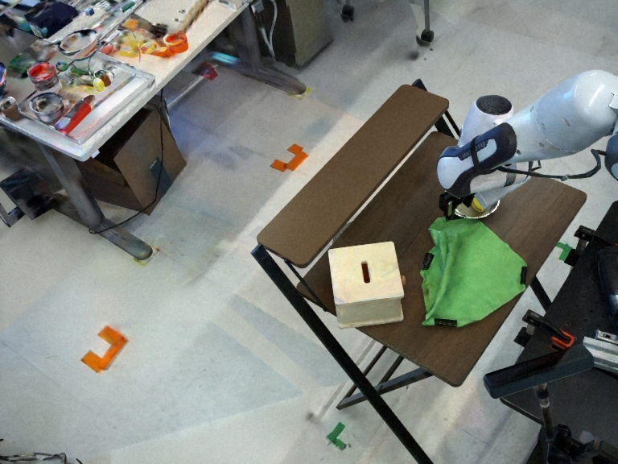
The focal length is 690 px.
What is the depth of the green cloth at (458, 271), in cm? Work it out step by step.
Real size ≈ 24.1 cm
Opposite edges: (420, 269), (526, 277)
Apparent size = sqrt((526 - 420)^2 + (277 - 269)^2) = 106 px
Distance = focal length * real size / apparent size = 690 * 24.1 / 106 = 156.9 cm
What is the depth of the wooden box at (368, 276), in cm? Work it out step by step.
Real size ≈ 18.1 cm
Opposite edges: (364, 245), (374, 324)
Apparent size = sqrt((374 - 364)^2 + (324 - 245)^2) = 80 px
Distance = focal length * real size / apparent size = 690 * 18.1 / 80 = 156.1 cm
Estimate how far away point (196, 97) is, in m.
3.234
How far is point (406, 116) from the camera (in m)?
1.775
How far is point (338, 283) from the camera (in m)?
1.502
